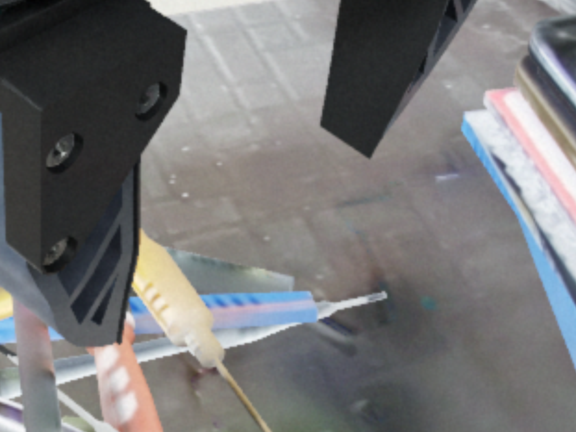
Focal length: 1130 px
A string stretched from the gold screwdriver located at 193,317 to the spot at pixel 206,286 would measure 39 millimeters.
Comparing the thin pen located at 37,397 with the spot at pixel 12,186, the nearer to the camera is the spot at pixel 12,186.
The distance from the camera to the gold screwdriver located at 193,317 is 308 millimeters.
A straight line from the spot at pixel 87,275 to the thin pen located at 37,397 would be 107 millimeters long.
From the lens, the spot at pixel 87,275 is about 182 millimeters away.
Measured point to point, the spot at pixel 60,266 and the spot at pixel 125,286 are 42 millimeters apart.
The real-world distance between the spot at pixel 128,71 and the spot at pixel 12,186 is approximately 21 millimeters.
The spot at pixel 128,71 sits 145 millimeters from the camera.
